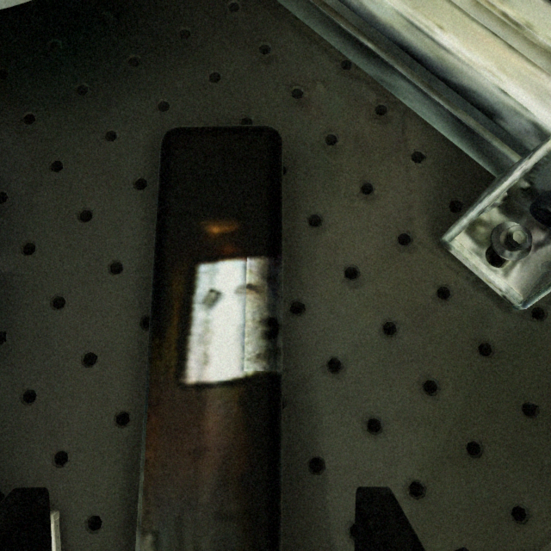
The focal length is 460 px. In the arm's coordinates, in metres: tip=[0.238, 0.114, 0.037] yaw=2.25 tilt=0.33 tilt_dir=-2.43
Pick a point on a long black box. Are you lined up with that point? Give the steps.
Long black box: at (220, 422)
Going straight down, the gripper lands at: (218, 479)
Offset right in the image ~ 0.000 m
Offset up in the image ~ 0.016 m
Image right, in the arm's axes = (cos(yaw), sin(yaw)) = (cos(2.25), sin(2.25)) = (-0.628, 0.778)
Image up, in the arm's axes = (-sin(yaw), cos(yaw)) = (-0.778, -0.628)
Move = offset right * image right + offset up * image up = 0.000 * (-0.628, 0.778) + 0.016 * (-0.778, -0.628) = (-0.012, -0.010) m
Target = tip + move = (0.238, 0.114) + (-0.012, -0.010) = (0.226, 0.104) m
Length of the move = sqrt((-0.012)**2 + (-0.010)**2) = 0.016 m
Lined up (within 0.02 m)? 0.016 < 0.02, so yes
